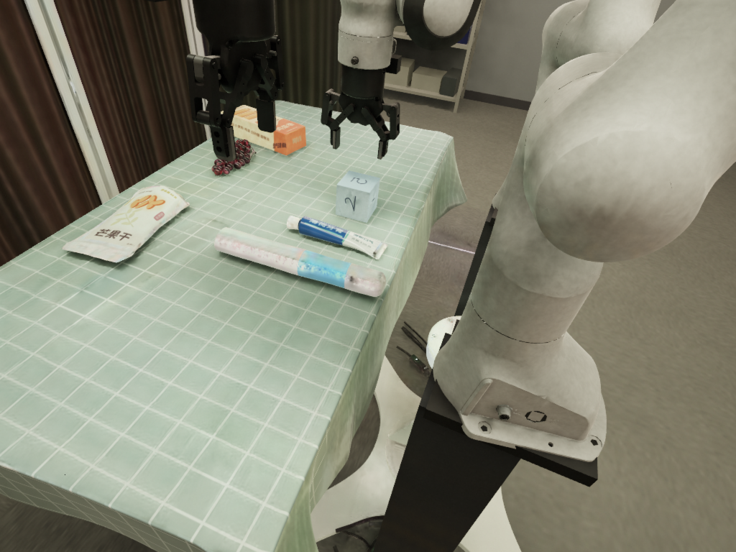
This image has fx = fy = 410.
Prompt: Which of the white snack bag at column 108, row 239 and the spot at column 611, row 251 is the camera farther from?
Response: the white snack bag at column 108, row 239

Prompt: Tell me the distance between the blue numbered cube at column 356, row 185 and the white snack bag at column 108, row 239. (in cm) Round it. Don't use digits.
Response: forty-five centimetres

Prompt: distance camera the blue numbered cube at column 356, row 185
(in cm) Round it. Don't use digits.
Response: eighty-one centimetres

